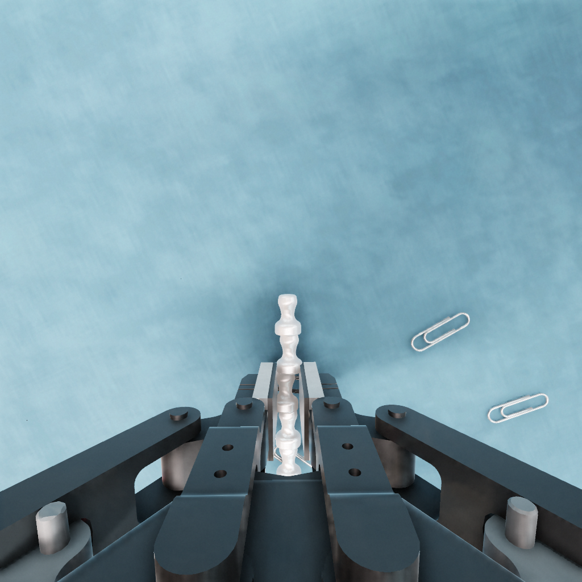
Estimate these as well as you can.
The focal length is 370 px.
Prompt: Camera-to-point at 8,307 range?
[A] 74.7 cm
[B] 16.6 cm
[C] 35.2 cm
[D] 7.8 cm
Response: B

Prompt: Camera-to-silver paperclip @ 431,329 range?
[A] 27.5 cm
[B] 16.5 cm
Response: B

Prompt: Camera-to-point at 118,87 range?
[A] 7.9 cm
[B] 59.5 cm
[C] 30.4 cm
[D] 15.5 cm
Response: D

Prompt: Camera-to-point at 183,485 range?
[A] 5.8 cm
[B] 18.5 cm
[C] 33.2 cm
[D] 10.3 cm
Response: D

Prompt: Camera-to-white knobbly rod @ 289,416 range?
[A] 15.1 cm
[B] 8.8 cm
[C] 44.7 cm
[D] 26.0 cm
Response: A

Prompt: Camera-to-point at 35,56 range?
[A] 15.4 cm
[B] 44.4 cm
[C] 31.2 cm
[D] 21.9 cm
Response: A

Prompt: What's the distance to the point at 57,70 from the camera position?
[A] 29.4 cm
[B] 15.4 cm
[C] 8.1 cm
Response: B

Prompt: For this image, determine the depth of the point at 491,478.
[A] 17.1 cm
[B] 7.8 cm
[C] 3.6 cm
[D] 37.1 cm
Response: B

